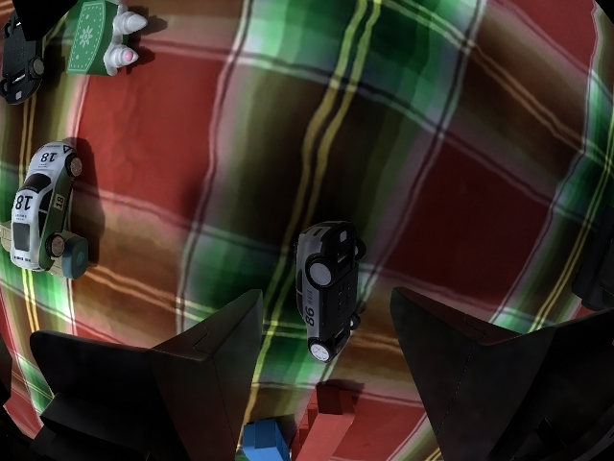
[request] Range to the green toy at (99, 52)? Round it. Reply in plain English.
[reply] Close to 0.08 m.
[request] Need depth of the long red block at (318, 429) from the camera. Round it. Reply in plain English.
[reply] About 0.14 m.
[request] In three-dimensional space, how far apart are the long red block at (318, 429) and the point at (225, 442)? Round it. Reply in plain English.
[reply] That's roughly 0.10 m.
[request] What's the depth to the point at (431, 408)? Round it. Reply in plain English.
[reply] 0.07 m, roughly.
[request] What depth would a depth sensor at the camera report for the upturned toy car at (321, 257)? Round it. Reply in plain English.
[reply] Approximately 0.10 m.
